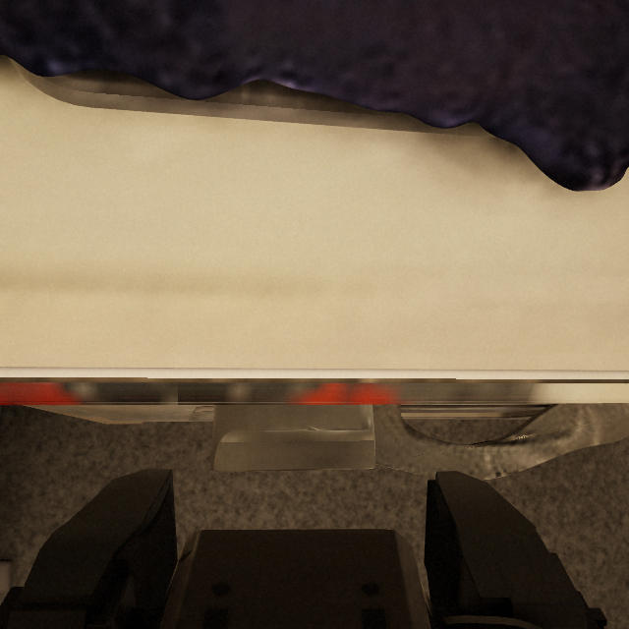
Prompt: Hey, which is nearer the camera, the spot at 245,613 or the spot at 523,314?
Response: the spot at 245,613

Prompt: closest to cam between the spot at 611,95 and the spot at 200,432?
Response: the spot at 611,95

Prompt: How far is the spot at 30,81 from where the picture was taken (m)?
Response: 0.116 m

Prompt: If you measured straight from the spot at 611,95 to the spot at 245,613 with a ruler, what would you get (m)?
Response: 0.089 m

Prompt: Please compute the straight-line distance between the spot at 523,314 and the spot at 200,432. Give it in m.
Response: 0.681 m

